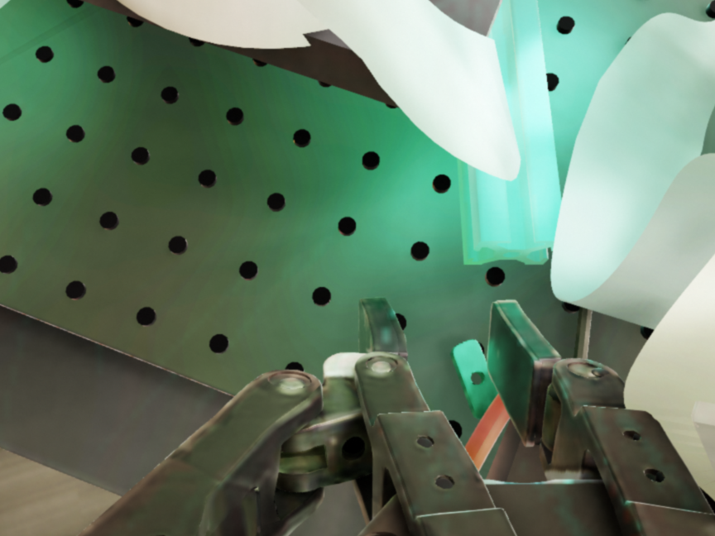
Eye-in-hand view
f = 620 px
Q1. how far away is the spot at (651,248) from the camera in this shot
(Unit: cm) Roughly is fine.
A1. roughly 16 centimetres

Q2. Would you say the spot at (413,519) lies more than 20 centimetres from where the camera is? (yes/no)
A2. no

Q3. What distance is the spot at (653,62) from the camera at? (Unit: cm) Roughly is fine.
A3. roughly 20 centimetres

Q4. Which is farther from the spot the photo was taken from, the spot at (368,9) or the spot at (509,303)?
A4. the spot at (509,303)

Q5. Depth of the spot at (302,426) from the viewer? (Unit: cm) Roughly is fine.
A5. roughly 12 centimetres

